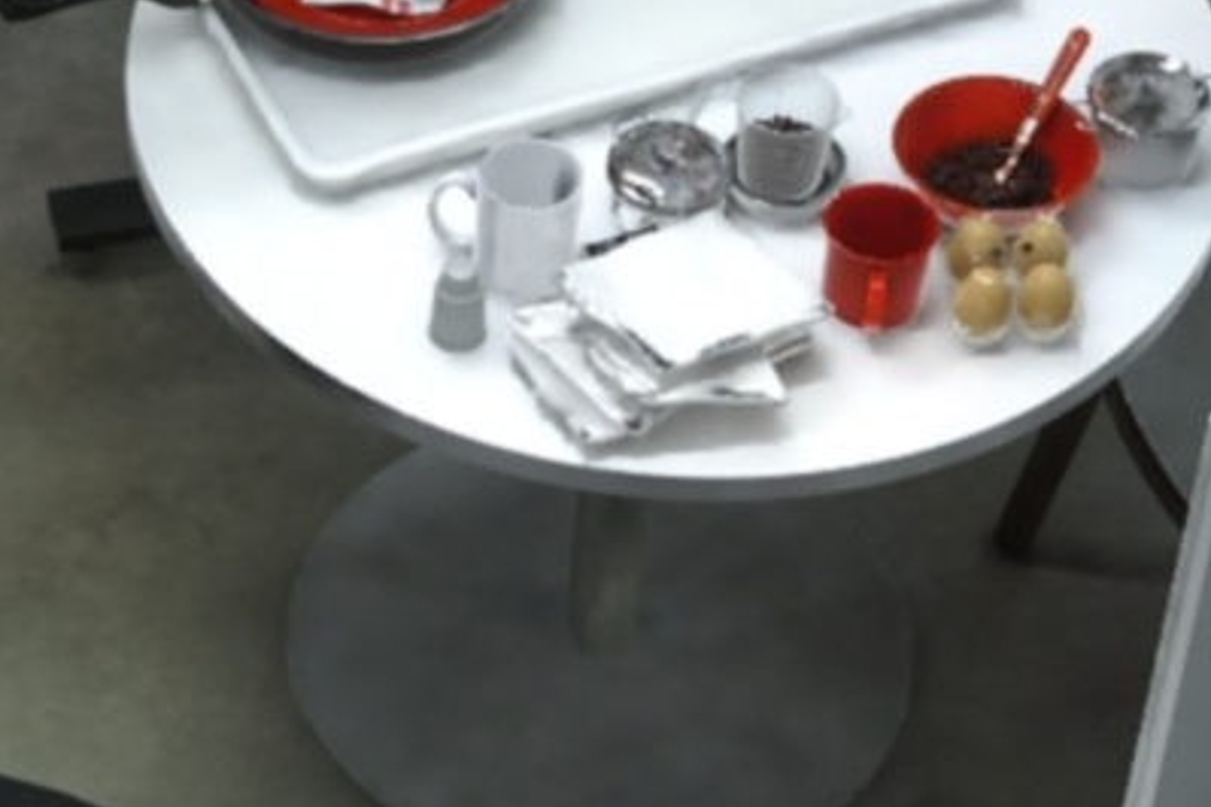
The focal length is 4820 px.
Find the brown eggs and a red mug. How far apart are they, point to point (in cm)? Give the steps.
Brown eggs: at (993, 265), depth ~ 370.8 cm
Red mug: at (893, 250), depth ~ 379.0 cm
Gap across the image ~ 7.2 cm
Depth gap = 379.0 - 370.8 = 8.2 cm
Distance = sqrt(gap across the image**2 + depth gap**2) = sqrt(7.2**2 + 8.2**2) = 10.9 cm
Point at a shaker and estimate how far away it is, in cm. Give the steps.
Position in the image: (453, 286)
Edge pixels: (458, 255), (458, 351)
Apparent size = 351 - 255 = 96 px
Actual size ~ 7.7 cm
Depth = focal length * actual size / apparent size = 4820 * 7.7 / 96 = 386.6 cm
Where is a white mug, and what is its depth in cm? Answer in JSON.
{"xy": [535, 229], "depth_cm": 370.8}
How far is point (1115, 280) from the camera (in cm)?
380.1
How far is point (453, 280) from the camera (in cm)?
368.5
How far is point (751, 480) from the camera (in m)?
3.661
